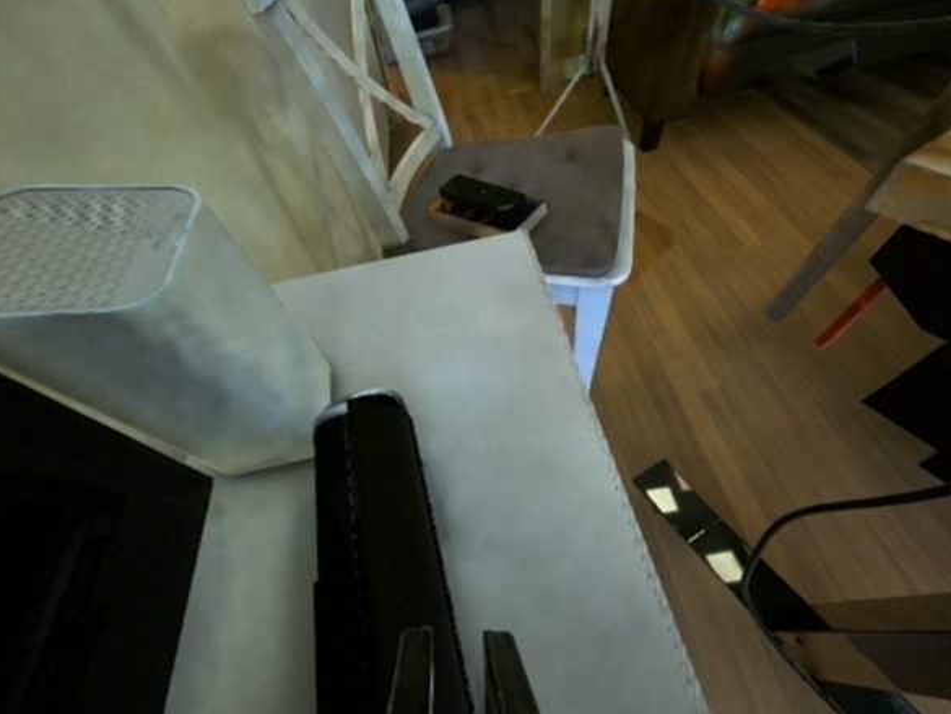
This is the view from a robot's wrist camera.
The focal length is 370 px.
Question: sideways offset the white router at (210, 337) vs gripper
Round it. Reply in plain English.
Answer: 12 centimeters left to line up with the white router at (210, 337).

Question: Do I correct left or right to get aligned with the spot at pixel (52, 654)? Tell me briefly.
Answer: I'd say left.

Question: Relative to the hand, does the spot at pixel (51, 343) fall on the left or right? Tell me briefly.
Answer: It's left for the spot at pixel (51, 343).

Question: Looking down the gripper's axis, how far ahead of the tips is the white router at (210, 337)? Round it. Tell me briefly.
Answer: About 10 centimeters, forward only.

Question: How much more must the gripper move forward for its fingers to be level with the spot at pixel (52, 654)? Round it. Tell me briefly.
Answer: 7 centimeters or so.

Question: how far forward along the gripper's pointing direction is the spot at pixel (51, 343) relative to the finger tips
Round it. Tell me briefly.
Answer: It's 7 centimeters.

